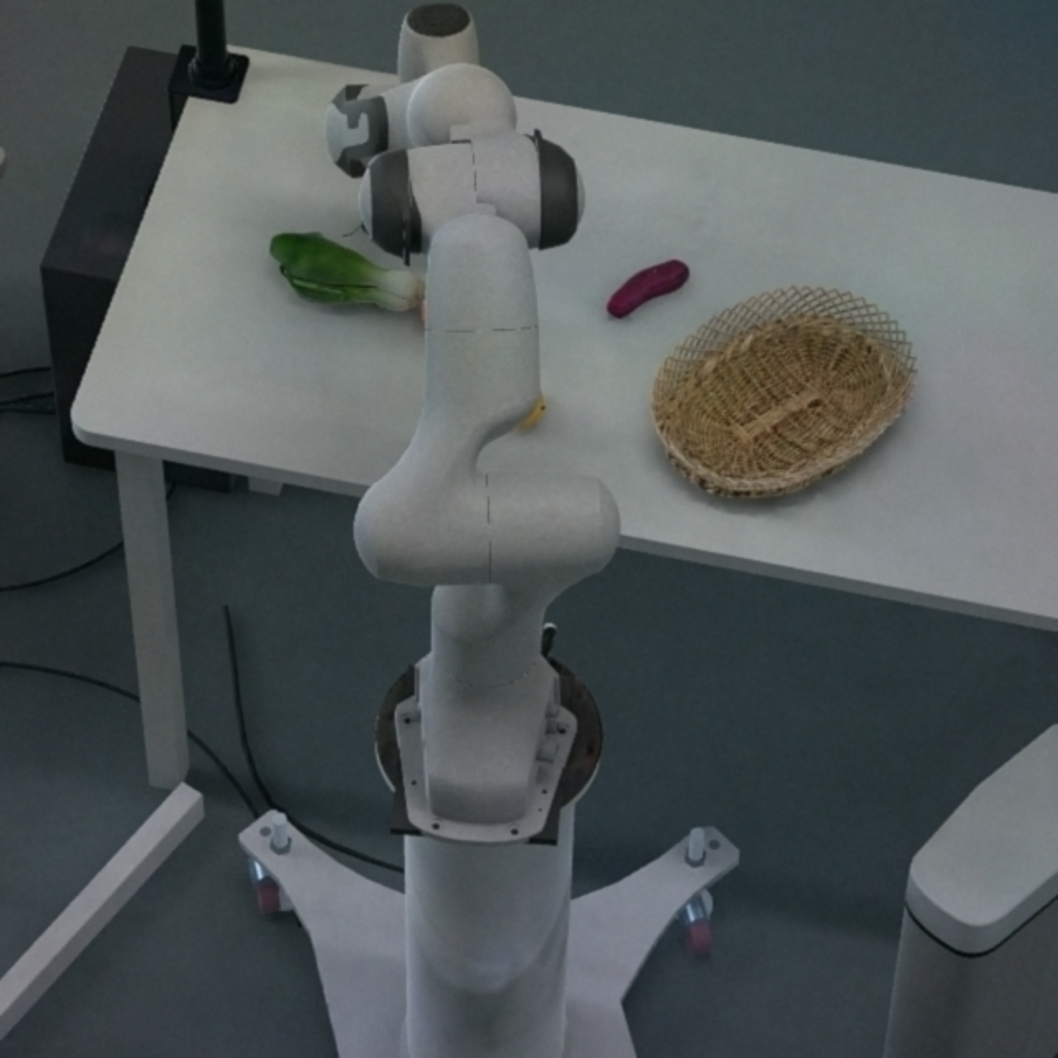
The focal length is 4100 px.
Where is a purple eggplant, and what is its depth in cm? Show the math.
Location: (629, 291)
Edge pixels: (606, 307), (687, 265)
Span in the image = √((687 - 606)² + (307 - 265)²) = 91 px
Real span ≈ 10.8 cm
Depth = focal length × real span / span in the image = 4100 × 10.8 / 91 = 486.6 cm
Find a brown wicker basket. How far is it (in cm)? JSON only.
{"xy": [822, 410], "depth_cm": 449.7}
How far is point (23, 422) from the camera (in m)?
5.436
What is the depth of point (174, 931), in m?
4.966
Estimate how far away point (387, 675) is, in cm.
519.9
